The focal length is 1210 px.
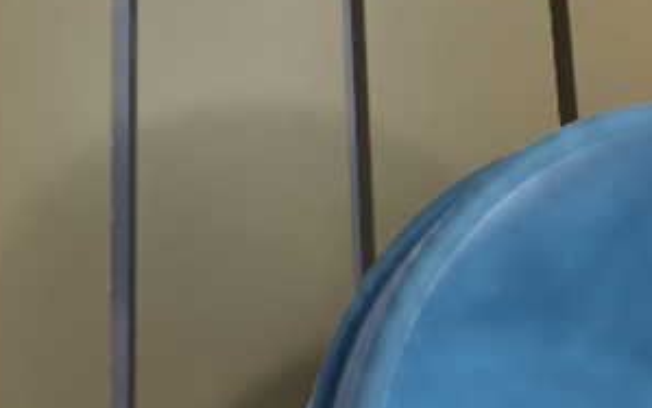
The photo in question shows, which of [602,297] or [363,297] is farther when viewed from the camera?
[602,297]

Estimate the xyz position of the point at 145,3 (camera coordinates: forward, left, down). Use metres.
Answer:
(0.269, 0.041, -0.045)

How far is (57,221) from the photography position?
0.25 meters

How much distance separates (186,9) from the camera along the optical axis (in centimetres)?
27.2

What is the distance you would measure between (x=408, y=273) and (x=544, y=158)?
1.19 inches

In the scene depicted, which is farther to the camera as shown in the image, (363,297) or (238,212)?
(238,212)

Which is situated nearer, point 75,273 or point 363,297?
point 363,297

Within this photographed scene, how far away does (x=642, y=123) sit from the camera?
0.662 feet

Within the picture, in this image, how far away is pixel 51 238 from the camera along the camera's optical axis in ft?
0.82

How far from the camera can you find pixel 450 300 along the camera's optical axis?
0.786 ft

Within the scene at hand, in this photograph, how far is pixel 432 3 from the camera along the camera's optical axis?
0.967 ft

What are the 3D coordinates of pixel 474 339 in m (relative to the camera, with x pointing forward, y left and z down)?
(0.252, -0.030, 0.028)

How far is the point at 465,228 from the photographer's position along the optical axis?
0.609ft

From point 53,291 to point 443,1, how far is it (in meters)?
0.12

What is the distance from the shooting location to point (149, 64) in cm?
26.6

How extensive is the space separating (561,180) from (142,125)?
3.77 inches

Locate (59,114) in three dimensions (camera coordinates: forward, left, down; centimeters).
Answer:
(25.7, 5.7, -1.9)

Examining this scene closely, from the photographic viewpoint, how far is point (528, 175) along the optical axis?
19.2 centimetres

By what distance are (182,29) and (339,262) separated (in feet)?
0.21

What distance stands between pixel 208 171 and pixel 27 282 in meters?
0.05
